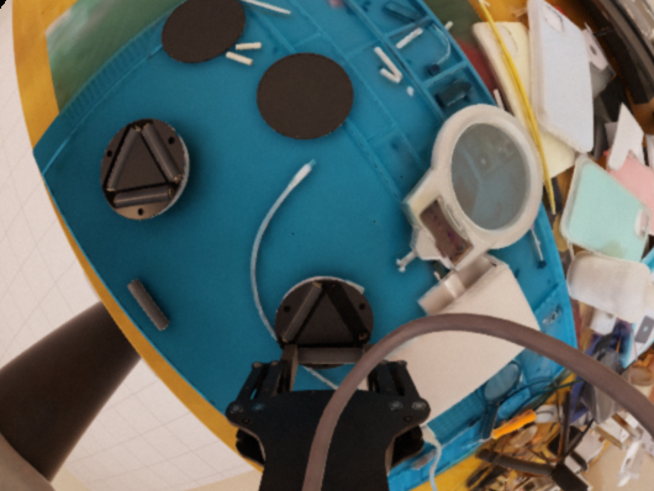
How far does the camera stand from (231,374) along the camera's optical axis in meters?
0.208

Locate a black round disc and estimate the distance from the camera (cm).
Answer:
(326, 103), 18.2 cm

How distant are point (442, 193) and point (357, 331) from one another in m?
0.113

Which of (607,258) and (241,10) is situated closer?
(241,10)

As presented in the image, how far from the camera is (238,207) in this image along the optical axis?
19.0 centimetres

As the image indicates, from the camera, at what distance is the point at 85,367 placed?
0.246 metres

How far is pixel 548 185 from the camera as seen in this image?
0.201 m

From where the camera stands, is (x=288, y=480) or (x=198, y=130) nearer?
(x=288, y=480)

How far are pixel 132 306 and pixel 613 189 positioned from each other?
1.566 ft

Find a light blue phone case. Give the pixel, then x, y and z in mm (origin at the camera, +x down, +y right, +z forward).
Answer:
[571,93], at (-154, 236, 182)

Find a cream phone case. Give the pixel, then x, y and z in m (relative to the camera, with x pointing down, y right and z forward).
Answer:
(490, 46), at (-0.176, 0.139, 0.181)

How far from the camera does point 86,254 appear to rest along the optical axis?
0.583 feet

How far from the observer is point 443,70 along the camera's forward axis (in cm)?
19.1

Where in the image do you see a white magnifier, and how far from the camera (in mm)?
(481, 146), 188 mm

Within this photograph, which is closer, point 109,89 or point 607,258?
point 109,89

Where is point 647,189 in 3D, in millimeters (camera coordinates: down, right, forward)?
(-83, 416, 204)

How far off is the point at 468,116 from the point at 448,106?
0.086 ft

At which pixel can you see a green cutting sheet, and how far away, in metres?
[128,11], 0.151 metres

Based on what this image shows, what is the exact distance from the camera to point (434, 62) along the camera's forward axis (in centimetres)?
18.9

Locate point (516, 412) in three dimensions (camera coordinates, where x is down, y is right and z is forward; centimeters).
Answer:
(20.0, 22.9, 25.4)

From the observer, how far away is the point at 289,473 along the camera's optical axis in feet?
0.246

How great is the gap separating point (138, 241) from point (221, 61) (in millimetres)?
145
